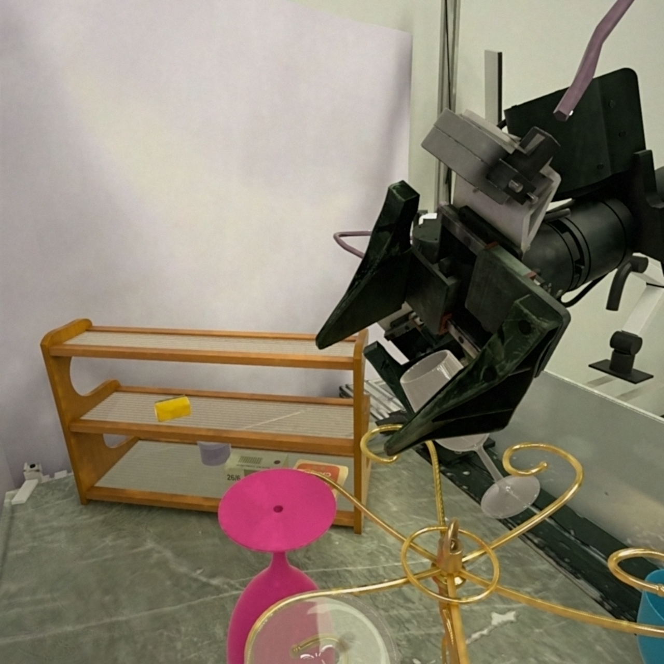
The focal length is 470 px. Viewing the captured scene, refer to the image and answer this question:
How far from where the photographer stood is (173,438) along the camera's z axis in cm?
71.9

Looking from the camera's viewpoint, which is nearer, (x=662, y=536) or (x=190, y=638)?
(x=190, y=638)

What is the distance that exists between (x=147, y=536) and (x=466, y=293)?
25.95 inches

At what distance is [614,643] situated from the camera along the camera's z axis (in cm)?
55.2

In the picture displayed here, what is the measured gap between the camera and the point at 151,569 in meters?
0.67

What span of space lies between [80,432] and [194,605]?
0.34 meters

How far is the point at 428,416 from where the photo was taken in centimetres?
26.7

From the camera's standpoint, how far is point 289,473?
330 mm

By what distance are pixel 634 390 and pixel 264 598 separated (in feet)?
4.14

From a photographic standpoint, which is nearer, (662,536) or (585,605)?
(585,605)

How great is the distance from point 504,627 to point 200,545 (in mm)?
434

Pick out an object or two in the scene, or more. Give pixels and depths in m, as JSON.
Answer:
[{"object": "wine glass rack", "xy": [449, 550], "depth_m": 0.267}, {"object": "clear wine glass", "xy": [522, 488], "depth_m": 0.496}, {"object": "pink wine glass", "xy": [285, 524], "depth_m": 0.288}]

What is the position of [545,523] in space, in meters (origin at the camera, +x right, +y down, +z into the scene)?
(0.338, 0.302, 0.736)

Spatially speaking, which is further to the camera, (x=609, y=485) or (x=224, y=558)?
(x=609, y=485)

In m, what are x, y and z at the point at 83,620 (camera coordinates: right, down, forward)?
(-0.317, 0.368, 0.594)

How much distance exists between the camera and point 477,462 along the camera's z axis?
881mm

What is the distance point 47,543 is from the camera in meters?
0.72

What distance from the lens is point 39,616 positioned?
0.60 meters
